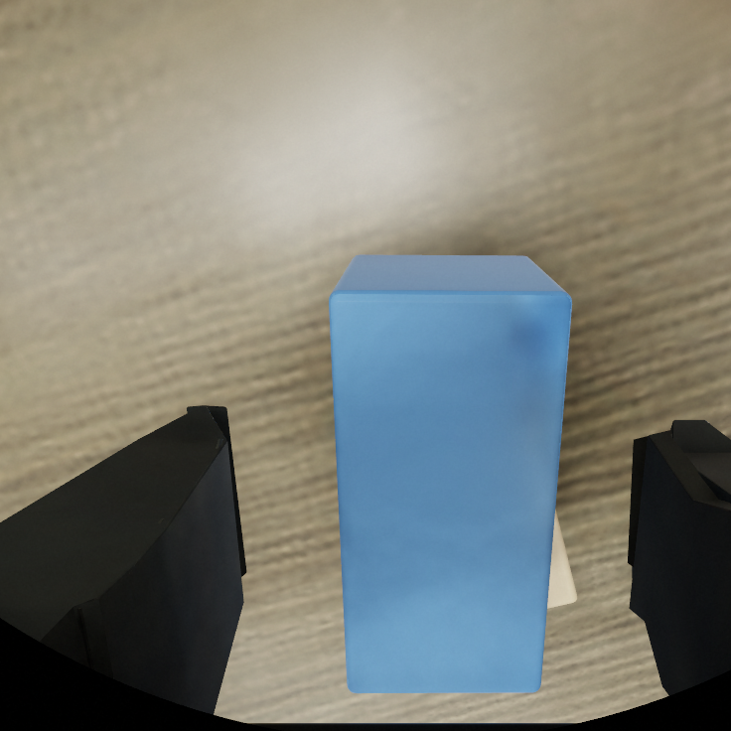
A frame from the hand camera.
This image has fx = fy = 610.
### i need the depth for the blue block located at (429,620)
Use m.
0.084 m

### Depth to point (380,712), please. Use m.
0.166 m

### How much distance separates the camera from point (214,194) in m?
0.124 m

